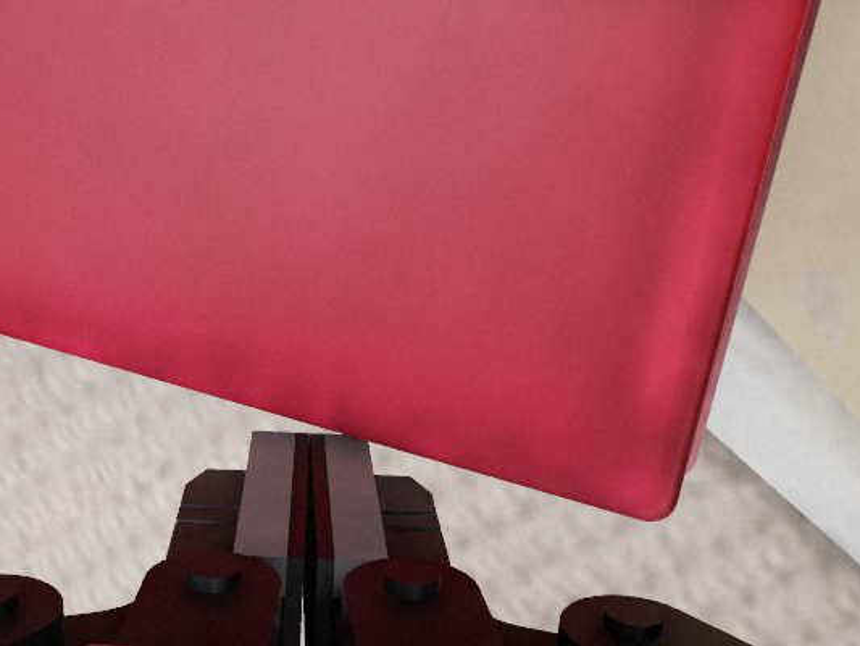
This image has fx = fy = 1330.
### I want to know the distance between the gripper fingertips and the point at (818, 407). [millimetres] Answer in JSON.
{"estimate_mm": 123}

### The point at (2, 184) is the target. How far do I shift sideways and vertically to align (millimetres)? Answer in JSON. Positive means right and down.
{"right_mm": -36, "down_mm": -37}

### Quick check: fingertips to the point at (2, 184), along the approach axis, how far (millimetres)? Answer in JSON.
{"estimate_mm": 18}

